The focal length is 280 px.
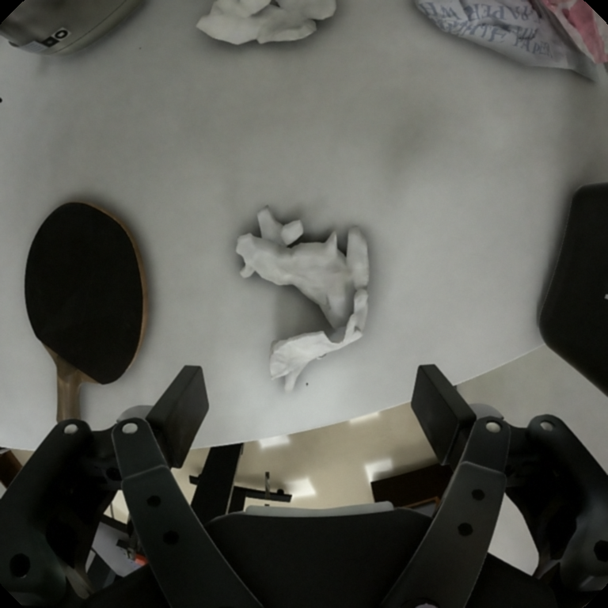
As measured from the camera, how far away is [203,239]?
0.617ft

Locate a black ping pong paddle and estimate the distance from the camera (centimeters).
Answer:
[97, 315], 19.3 centimeters

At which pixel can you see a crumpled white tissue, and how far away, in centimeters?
(344,275), 18.1 centimeters

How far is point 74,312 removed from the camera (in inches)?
7.55

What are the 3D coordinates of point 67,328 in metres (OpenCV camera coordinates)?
(-0.215, 0.022, 0.196)

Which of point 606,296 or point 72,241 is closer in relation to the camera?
point 606,296

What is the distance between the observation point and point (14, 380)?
23.5 centimetres

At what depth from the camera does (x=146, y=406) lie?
79 mm

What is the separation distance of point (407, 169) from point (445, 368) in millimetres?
163

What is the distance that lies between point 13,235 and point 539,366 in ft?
3.117

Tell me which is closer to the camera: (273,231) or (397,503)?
(273,231)

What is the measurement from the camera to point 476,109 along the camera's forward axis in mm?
155

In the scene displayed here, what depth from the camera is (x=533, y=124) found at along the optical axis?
6.05 inches

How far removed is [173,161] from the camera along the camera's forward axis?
0.170 m

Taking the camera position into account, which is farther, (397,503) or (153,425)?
(397,503)

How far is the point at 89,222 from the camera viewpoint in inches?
6.79

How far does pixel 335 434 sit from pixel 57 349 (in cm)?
132.3

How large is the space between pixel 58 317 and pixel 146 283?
0.353 ft

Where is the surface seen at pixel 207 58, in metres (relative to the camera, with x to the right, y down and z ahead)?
(-0.071, -0.180, 0.146)
